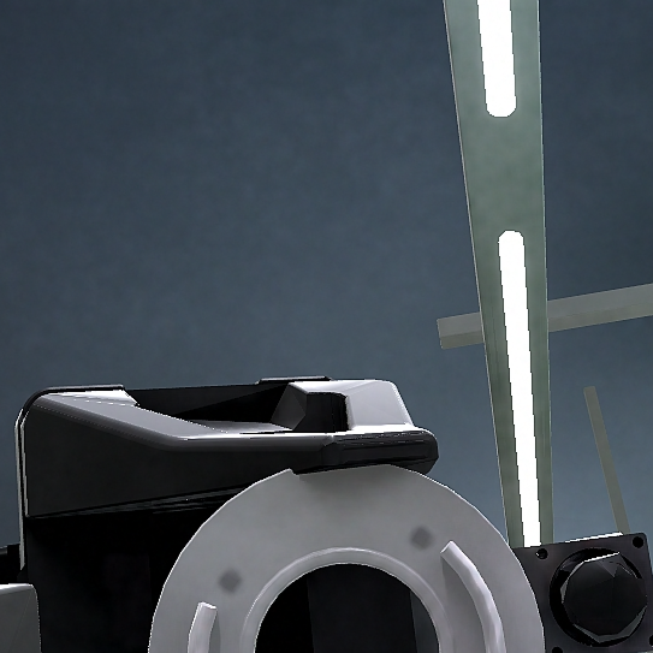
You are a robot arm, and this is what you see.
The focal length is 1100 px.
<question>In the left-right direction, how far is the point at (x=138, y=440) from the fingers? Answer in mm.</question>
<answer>left by 31 mm</answer>
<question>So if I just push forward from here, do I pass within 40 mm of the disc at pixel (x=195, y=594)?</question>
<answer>yep</answer>
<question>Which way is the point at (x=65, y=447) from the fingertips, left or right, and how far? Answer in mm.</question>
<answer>left by 46 mm</answer>
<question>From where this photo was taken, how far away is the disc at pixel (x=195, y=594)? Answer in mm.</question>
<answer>128 mm</answer>
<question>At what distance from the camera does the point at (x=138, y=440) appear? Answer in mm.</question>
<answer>156 mm</answer>
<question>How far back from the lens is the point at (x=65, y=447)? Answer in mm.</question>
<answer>171 mm</answer>
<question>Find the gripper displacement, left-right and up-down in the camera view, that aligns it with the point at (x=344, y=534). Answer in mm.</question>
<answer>left by 1 mm, up by 5 mm</answer>
